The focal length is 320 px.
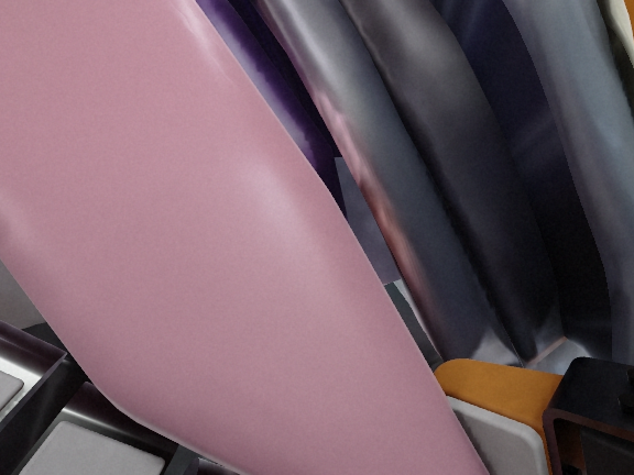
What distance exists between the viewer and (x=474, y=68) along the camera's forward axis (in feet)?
0.484

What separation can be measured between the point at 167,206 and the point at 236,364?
0.122 ft

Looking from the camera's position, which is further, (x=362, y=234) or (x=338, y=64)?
(x=362, y=234)

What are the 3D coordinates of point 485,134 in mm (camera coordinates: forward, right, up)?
(149, 82, 50)

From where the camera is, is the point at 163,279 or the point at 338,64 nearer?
the point at 163,279

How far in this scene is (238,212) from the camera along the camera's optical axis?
7.5cm

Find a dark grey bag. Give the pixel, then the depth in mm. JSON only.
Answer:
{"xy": [444, 140], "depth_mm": 150}

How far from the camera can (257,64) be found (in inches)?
6.52

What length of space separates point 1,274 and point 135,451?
13.9 cm

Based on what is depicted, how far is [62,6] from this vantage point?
9.6 centimetres

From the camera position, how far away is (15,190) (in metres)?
0.072

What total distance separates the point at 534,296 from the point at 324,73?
154 millimetres

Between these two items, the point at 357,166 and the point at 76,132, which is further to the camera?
the point at 357,166

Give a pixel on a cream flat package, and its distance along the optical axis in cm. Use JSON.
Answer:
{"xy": [624, 52], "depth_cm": 11.3}

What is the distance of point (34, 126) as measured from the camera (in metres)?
0.078

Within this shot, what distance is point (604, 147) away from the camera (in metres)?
0.114

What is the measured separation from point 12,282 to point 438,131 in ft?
0.710

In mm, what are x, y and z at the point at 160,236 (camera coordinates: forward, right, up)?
(72, -33, 0)

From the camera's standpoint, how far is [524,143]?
0.453 feet
